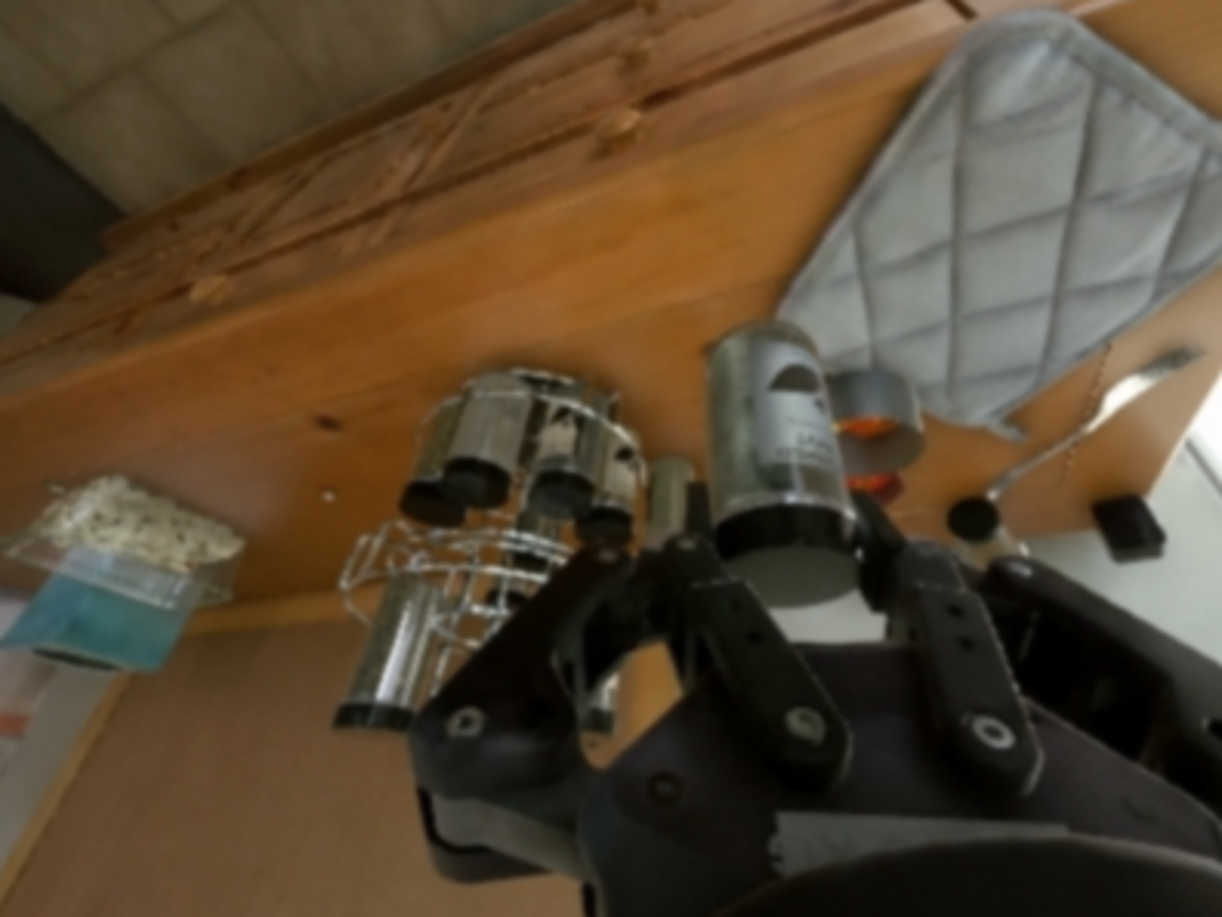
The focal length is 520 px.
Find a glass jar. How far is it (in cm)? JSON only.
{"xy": [754, 396], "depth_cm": 16.3}
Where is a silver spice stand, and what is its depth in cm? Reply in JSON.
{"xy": [538, 378], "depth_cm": 39.1}
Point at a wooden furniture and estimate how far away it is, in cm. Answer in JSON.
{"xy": [183, 257], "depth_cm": 78.6}
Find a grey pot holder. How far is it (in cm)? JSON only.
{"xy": [1007, 233], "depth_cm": 28.2}
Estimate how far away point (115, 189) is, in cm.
119.6
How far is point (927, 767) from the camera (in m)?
0.072
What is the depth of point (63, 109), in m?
1.067
